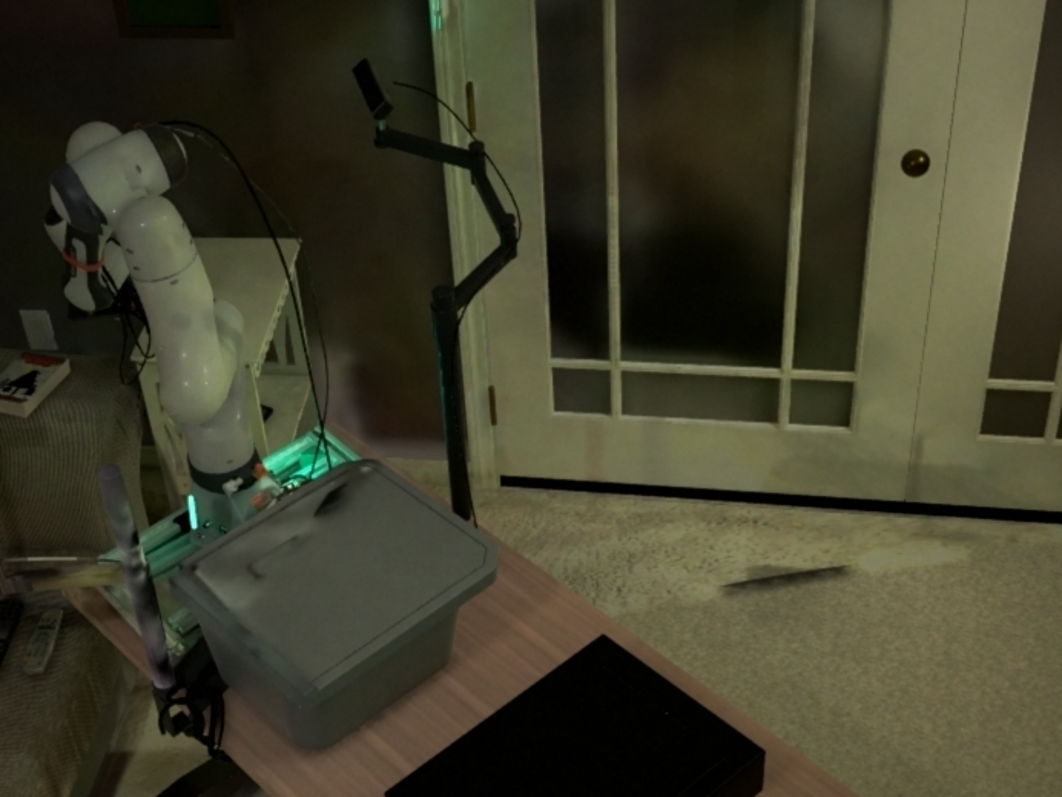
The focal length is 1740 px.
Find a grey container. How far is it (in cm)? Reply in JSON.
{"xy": [293, 634], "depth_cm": 255.5}
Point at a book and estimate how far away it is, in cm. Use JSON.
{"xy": [16, 395], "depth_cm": 342.9}
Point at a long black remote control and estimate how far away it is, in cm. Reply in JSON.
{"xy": [11, 611], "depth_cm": 337.3}
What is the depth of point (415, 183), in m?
3.64
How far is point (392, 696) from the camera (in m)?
2.67
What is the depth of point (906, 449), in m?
3.79
